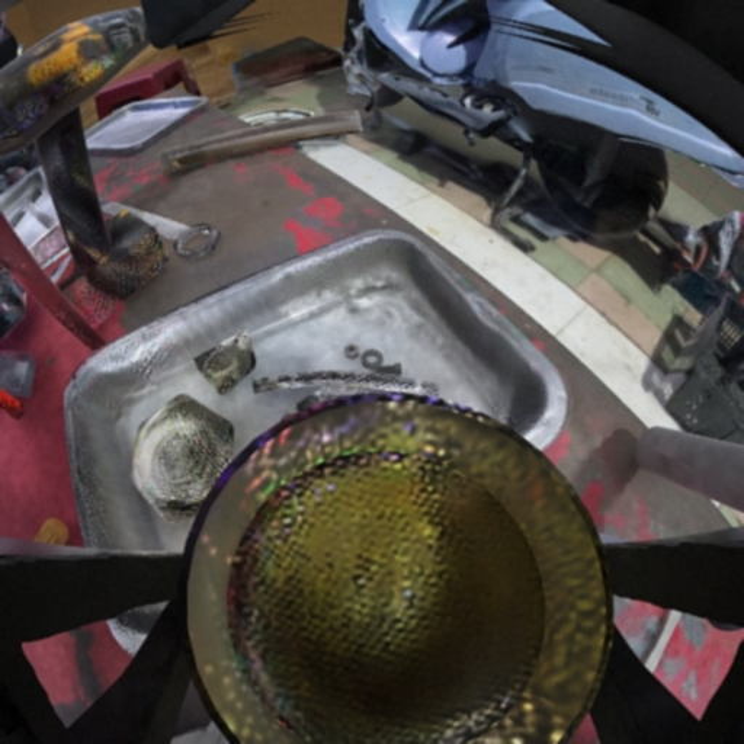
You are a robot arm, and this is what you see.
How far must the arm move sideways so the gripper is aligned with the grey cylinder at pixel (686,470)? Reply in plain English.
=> The TCP must translate sideways to align with the grey cylinder at pixel (686,470), by 164 mm to the right.
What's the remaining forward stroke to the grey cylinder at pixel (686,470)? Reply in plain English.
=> Ignoring sideways offset, the grey cylinder at pixel (686,470) is ahead of the fingertips along the tool axis by 74 mm.
